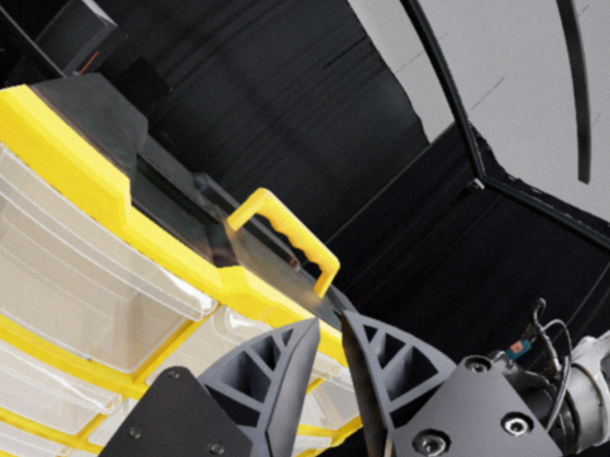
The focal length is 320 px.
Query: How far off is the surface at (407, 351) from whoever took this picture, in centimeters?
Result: 7.7
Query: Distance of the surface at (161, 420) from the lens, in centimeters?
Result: 4.5
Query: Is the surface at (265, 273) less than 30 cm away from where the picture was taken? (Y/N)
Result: Y
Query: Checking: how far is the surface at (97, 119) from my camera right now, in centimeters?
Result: 12.2
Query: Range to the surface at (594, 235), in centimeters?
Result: 95.6
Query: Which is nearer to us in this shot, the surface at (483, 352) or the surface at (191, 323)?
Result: surface at (191, 323)
